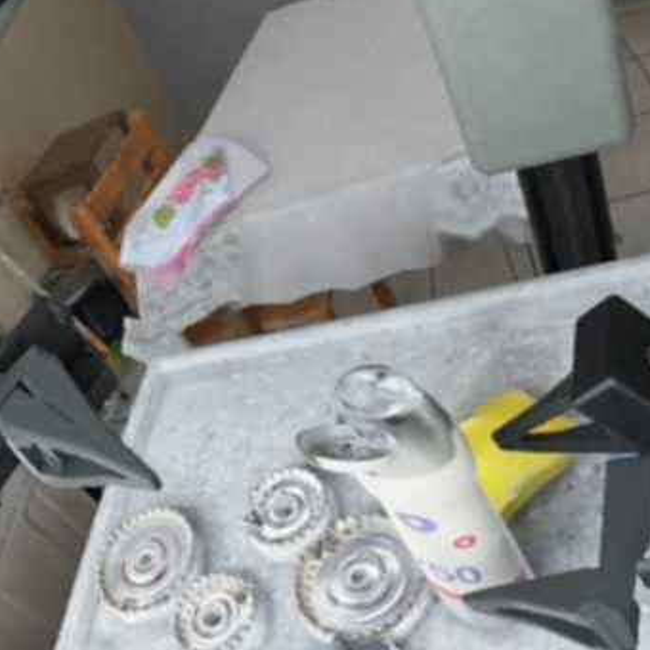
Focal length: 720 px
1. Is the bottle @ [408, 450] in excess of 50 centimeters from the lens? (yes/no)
No.
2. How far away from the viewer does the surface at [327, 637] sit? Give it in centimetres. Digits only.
42.2
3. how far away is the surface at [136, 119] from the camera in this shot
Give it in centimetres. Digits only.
157.5
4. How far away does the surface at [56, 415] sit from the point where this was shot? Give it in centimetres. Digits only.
31.8
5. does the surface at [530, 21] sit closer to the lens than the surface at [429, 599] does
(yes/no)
No.
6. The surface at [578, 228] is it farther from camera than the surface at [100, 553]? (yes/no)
Yes.
